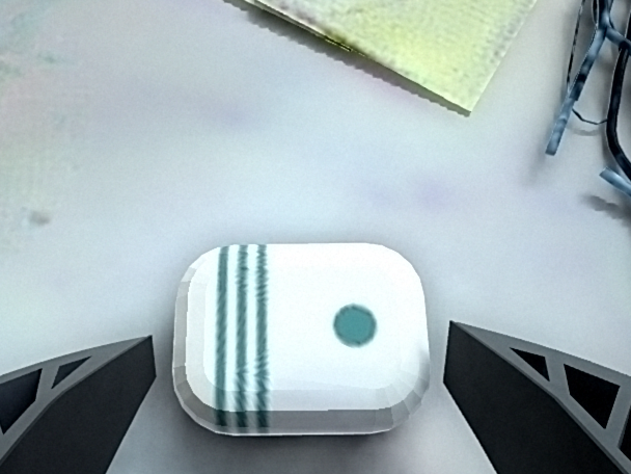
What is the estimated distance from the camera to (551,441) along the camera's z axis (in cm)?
8.6

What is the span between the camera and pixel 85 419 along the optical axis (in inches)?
3.63

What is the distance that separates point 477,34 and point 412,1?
2.3 cm

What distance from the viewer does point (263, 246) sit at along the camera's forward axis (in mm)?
137

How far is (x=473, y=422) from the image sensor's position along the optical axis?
114 mm

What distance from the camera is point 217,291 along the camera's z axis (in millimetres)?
128

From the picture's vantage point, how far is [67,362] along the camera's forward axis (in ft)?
0.34

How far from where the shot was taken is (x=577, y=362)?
0.331 feet

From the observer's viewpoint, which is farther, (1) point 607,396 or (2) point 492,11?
(2) point 492,11

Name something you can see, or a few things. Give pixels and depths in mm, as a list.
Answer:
- white earphone case (321, 339): 125 mm

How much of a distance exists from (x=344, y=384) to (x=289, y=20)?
120mm

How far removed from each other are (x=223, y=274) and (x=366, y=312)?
0.111 feet

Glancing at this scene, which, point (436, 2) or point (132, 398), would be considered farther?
point (436, 2)

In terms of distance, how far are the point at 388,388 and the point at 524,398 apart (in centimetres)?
3.4

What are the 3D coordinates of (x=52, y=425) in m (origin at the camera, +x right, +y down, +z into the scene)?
(-0.040, 0.029, 0.081)

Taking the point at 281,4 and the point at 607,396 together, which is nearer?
the point at 607,396

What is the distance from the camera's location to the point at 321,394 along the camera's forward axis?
4.74 inches

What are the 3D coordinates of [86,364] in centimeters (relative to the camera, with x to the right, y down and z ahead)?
(-4.3, 2.4, 10.1)
